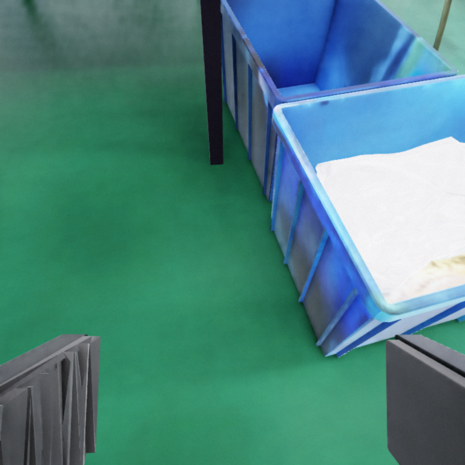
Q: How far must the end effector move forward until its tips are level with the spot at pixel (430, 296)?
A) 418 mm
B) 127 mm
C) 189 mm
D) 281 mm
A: D
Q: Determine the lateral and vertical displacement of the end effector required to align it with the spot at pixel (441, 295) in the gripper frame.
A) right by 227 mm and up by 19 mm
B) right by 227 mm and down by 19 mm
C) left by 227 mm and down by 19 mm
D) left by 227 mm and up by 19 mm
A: B
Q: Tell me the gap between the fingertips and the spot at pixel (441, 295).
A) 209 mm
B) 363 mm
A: B
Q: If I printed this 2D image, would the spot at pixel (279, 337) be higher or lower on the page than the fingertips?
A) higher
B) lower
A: A
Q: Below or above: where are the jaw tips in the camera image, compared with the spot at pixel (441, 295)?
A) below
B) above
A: A
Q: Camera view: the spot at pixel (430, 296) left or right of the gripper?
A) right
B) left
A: A
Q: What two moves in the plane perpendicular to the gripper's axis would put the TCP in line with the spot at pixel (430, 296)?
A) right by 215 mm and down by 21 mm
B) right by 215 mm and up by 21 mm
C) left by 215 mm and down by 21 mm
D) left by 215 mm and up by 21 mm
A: A
